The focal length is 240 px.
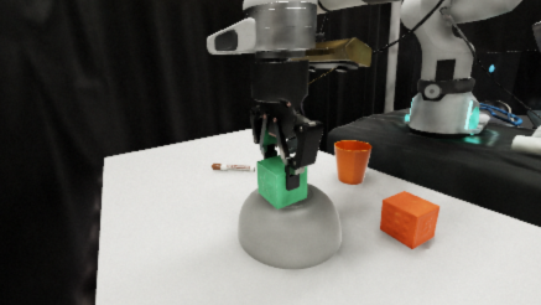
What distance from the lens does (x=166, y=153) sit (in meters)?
0.81

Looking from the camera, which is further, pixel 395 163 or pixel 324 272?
pixel 395 163

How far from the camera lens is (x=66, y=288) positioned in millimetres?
1014

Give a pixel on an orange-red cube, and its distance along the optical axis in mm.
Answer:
(398,217), 388 mm

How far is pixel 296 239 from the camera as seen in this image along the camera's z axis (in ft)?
1.11

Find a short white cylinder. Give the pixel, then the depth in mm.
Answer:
[535,145], 550 mm

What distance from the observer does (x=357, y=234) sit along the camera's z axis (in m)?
0.41

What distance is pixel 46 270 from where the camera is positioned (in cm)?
97.6

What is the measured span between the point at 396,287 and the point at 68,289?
1.31 meters

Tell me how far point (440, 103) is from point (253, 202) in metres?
0.61

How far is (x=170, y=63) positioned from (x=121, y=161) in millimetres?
506

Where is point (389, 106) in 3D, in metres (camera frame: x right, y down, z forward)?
(0.845, -0.355, 1.814)

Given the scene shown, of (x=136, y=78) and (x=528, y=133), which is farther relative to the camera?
(x=136, y=78)

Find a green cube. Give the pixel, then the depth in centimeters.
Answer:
(268, 175), 34.7 centimeters

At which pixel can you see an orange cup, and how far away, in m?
(354, 166), 0.546 m

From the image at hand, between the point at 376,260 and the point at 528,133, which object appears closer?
the point at 376,260

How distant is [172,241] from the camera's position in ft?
1.31

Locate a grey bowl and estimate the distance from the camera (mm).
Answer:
[313, 237], 345 mm

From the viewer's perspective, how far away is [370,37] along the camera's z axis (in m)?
1.65

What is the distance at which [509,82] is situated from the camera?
51.02 inches

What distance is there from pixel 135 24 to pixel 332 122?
4.140 ft

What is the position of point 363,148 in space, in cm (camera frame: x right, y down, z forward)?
(21.1, -1.6, 58.6)
